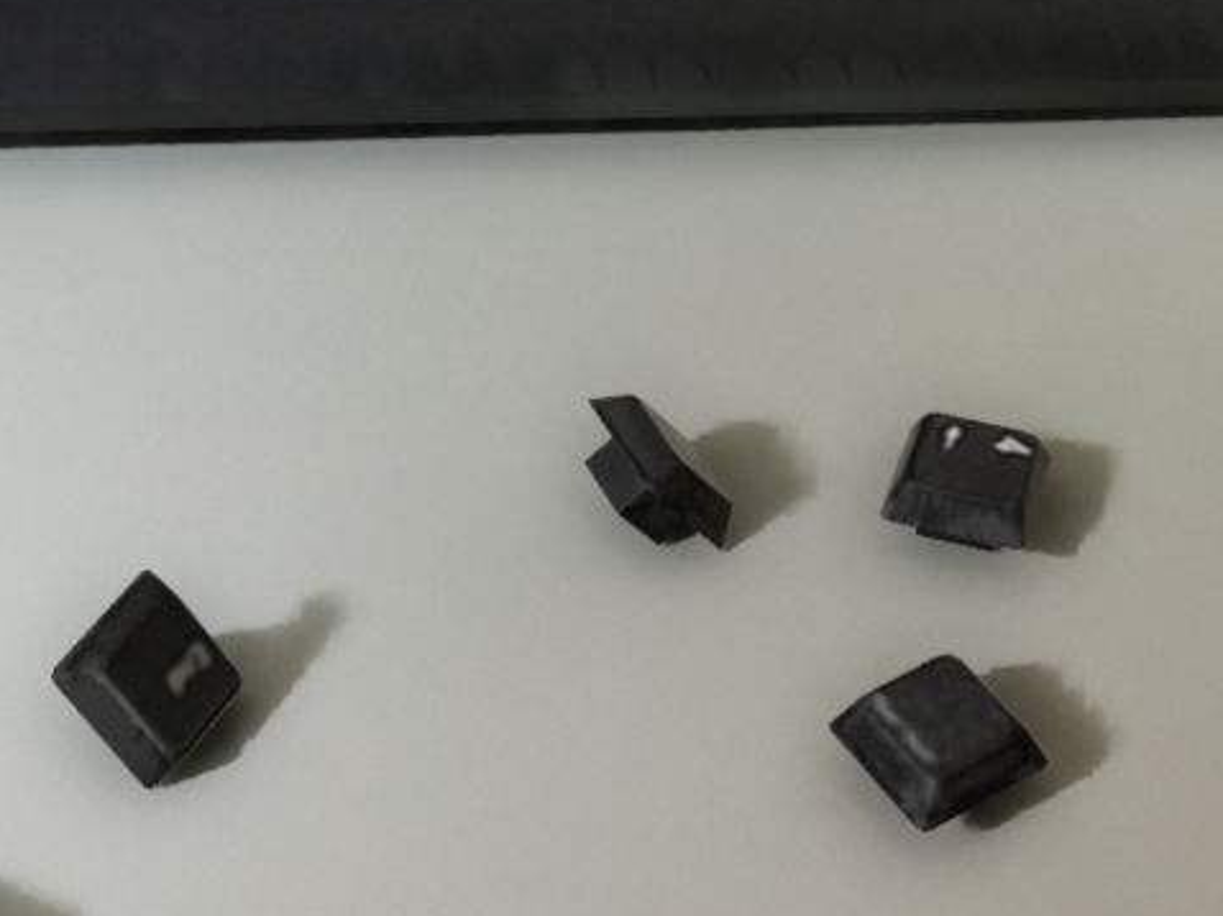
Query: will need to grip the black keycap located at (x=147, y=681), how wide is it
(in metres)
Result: about 0.017 metres
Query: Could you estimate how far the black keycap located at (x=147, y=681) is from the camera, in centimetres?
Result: about 23.6 centimetres
